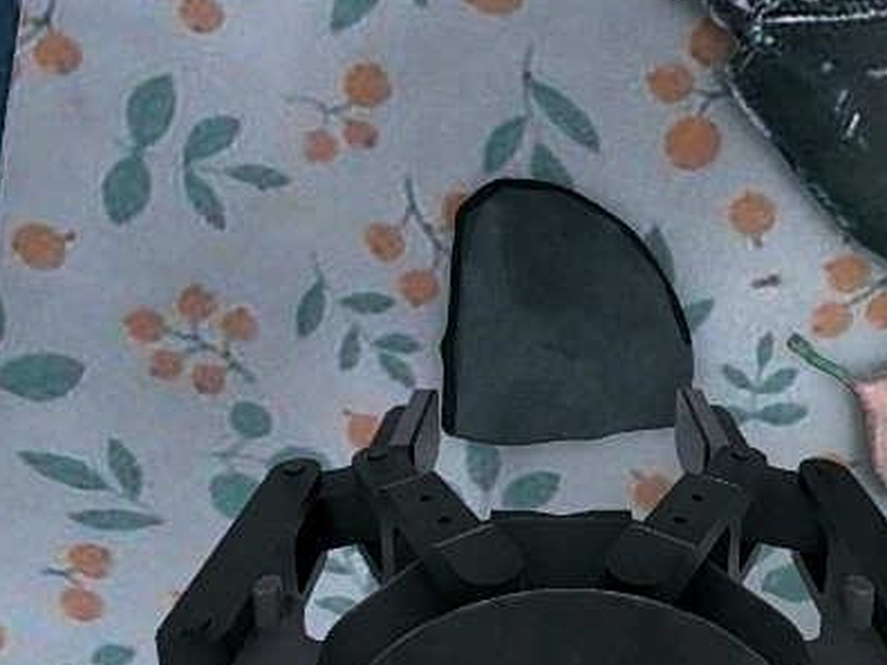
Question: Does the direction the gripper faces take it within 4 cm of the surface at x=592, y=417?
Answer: No

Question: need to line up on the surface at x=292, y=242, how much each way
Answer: Left: 13.3 cm, up: 2.4 cm

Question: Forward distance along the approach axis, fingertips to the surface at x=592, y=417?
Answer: Around 13.4 cm

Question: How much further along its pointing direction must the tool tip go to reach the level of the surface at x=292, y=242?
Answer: Around 14.0 cm

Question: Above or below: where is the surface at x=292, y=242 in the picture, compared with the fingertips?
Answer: Above

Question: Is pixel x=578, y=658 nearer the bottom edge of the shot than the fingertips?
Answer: Yes

